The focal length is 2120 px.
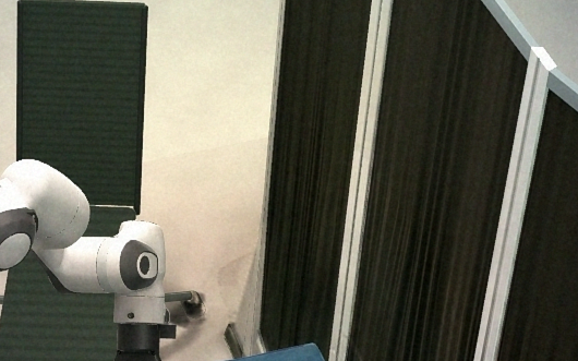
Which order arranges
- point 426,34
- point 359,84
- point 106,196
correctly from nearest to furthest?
point 426,34 < point 359,84 < point 106,196

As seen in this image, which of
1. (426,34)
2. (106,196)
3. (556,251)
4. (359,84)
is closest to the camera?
(556,251)

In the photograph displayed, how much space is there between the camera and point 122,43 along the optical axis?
4513 mm

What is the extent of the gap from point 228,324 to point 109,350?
2.428 ft

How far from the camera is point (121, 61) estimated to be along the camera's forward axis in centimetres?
453.5

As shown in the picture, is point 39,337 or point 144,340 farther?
point 39,337

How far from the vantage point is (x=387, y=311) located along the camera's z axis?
3.906 m

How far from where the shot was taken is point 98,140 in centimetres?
462.6

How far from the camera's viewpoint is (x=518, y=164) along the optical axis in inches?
127.39

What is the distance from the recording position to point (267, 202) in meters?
4.651

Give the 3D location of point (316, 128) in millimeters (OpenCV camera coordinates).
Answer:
(54, -102, 4128)

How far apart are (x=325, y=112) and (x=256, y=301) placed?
917 millimetres

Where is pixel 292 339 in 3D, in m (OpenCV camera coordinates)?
(0.008, 0.341, 4.543)

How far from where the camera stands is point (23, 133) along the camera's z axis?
15.131 ft

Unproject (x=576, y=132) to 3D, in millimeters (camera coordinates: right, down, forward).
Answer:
(419, -70, 3090)

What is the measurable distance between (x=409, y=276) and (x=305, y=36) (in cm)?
61.7

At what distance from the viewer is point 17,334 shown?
173.04 inches

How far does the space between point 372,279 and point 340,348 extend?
0.256m

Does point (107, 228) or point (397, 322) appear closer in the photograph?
point (397, 322)

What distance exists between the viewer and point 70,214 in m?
3.388

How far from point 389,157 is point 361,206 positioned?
18.3cm

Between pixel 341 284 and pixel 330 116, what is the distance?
32.2 cm

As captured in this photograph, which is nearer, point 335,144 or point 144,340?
point 144,340
